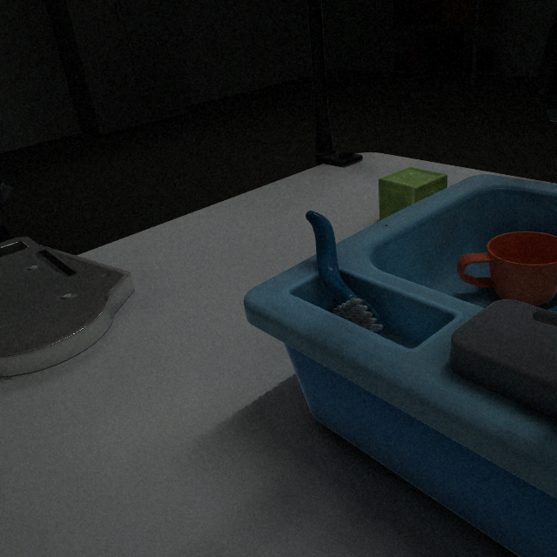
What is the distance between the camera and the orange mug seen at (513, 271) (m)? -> 0.374 m
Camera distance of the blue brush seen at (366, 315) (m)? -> 0.310 m
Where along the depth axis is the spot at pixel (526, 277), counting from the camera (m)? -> 0.372 m
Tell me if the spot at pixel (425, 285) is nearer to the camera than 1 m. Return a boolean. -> true
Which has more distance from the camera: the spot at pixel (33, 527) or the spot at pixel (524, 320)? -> the spot at pixel (33, 527)
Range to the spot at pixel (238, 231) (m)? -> 0.665 m
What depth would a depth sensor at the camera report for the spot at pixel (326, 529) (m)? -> 0.290 m
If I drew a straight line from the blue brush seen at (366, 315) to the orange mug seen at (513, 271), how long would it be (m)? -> 0.131 m
